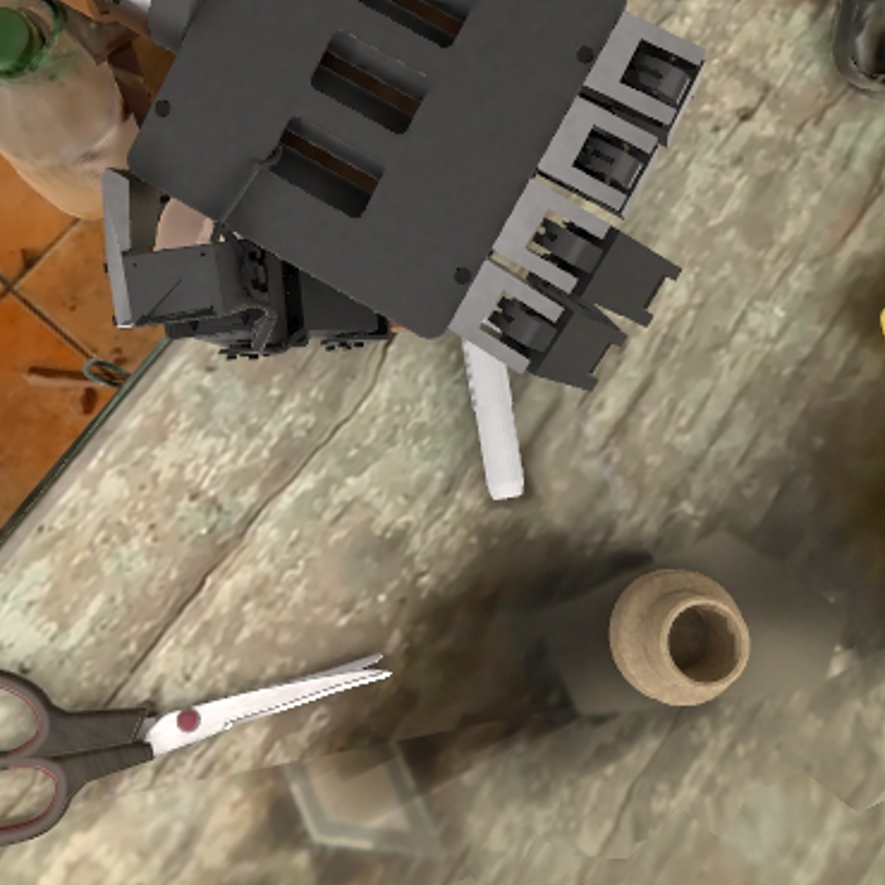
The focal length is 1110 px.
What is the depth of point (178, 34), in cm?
35.3
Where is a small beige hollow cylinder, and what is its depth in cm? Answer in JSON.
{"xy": [656, 627], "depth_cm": 44.8}
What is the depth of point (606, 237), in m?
0.357
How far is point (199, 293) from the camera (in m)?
0.348
